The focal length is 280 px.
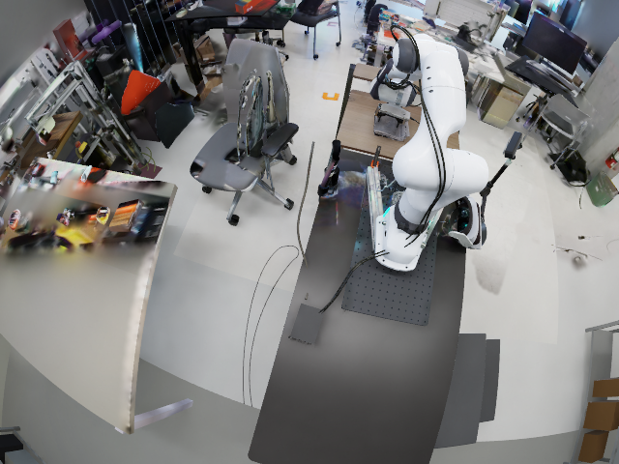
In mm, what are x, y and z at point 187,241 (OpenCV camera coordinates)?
(-844, 63, 1805)

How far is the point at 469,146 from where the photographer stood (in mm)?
2195

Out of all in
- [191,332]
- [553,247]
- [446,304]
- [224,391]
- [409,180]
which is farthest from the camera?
[553,247]

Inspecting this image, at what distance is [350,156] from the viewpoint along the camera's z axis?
3.678 ft

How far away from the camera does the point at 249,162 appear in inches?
59.47

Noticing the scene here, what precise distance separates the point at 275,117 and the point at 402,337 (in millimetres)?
1214

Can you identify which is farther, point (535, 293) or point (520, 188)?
point (520, 188)

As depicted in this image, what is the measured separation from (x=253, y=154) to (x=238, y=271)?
0.735 meters

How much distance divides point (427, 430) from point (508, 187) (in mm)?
2183

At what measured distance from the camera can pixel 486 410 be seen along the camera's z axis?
1.179m

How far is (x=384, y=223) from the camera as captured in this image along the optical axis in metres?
0.873

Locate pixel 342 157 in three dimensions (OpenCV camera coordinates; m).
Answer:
(0.137, -0.309, 1.118)

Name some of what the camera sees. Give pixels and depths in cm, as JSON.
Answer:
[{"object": "headset", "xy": [471, 220], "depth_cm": 85.4}]

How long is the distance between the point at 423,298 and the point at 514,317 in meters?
1.357

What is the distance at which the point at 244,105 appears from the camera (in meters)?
1.243

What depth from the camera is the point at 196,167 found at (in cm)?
150.1

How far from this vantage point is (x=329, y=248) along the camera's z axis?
965 mm
